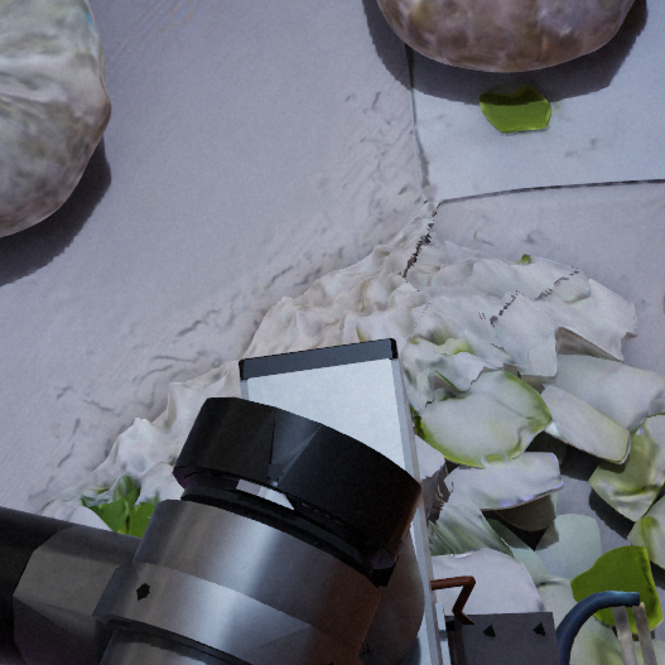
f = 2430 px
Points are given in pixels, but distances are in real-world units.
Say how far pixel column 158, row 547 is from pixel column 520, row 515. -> 463 millimetres
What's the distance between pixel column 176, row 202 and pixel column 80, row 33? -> 91 millimetres
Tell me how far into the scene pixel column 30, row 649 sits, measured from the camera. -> 527 millimetres
